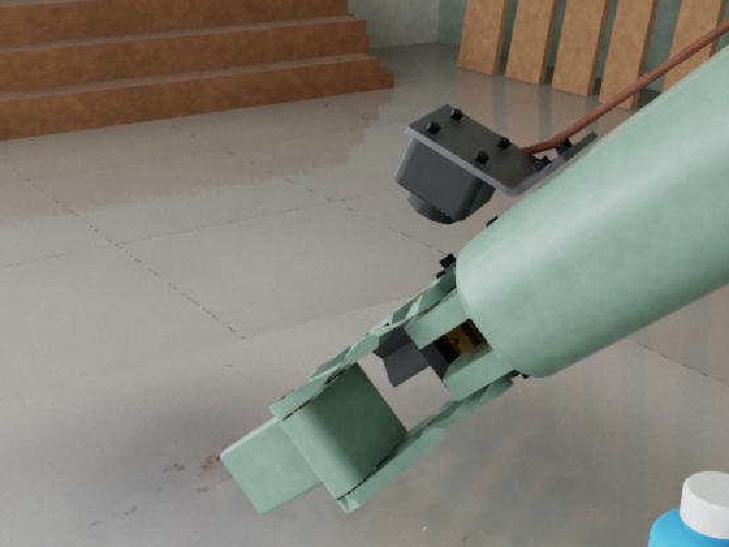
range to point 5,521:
1.40 m.
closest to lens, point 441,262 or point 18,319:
Point 441,262.
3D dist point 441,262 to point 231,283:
1.93 m.
